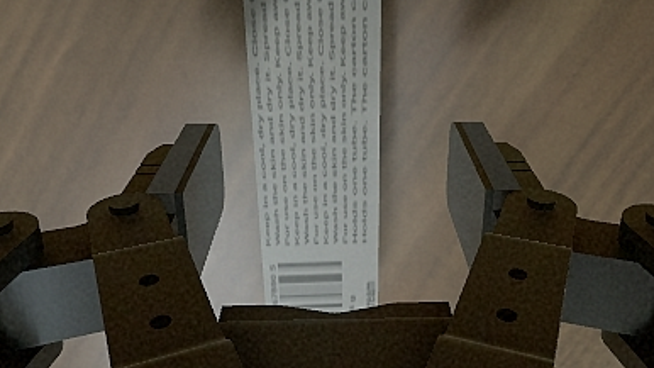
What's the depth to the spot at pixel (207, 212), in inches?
Estimated at 5.7in.
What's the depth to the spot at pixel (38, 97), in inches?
Estimated at 7.6in.
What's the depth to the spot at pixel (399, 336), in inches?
Estimated at 3.4in.
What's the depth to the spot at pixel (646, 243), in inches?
Estimated at 4.1in.
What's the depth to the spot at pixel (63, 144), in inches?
Estimated at 7.8in.
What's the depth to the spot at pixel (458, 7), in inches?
Estimated at 7.1in.
